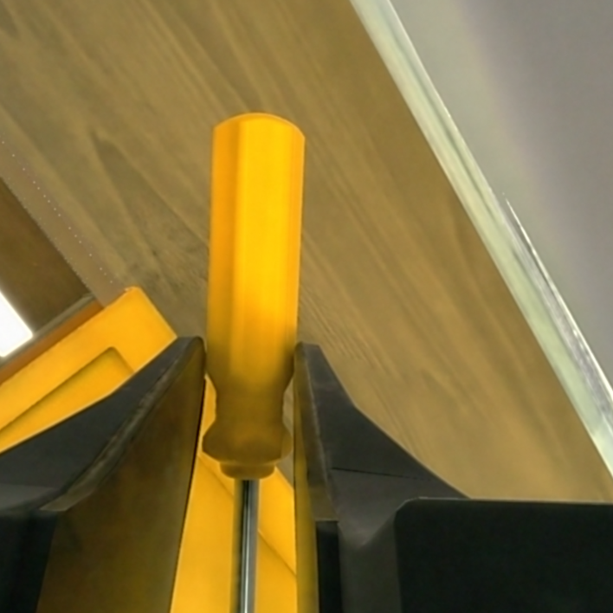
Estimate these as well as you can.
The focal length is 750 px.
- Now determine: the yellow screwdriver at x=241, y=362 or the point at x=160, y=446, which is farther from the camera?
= yellow screwdriver at x=241, y=362
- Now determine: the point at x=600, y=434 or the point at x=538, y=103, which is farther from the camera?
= point at x=600, y=434
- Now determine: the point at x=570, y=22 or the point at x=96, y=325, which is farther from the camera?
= point at x=570, y=22
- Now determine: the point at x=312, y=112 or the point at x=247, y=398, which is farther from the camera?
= point at x=312, y=112
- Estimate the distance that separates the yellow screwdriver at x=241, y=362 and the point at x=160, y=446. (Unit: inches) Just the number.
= 1.3
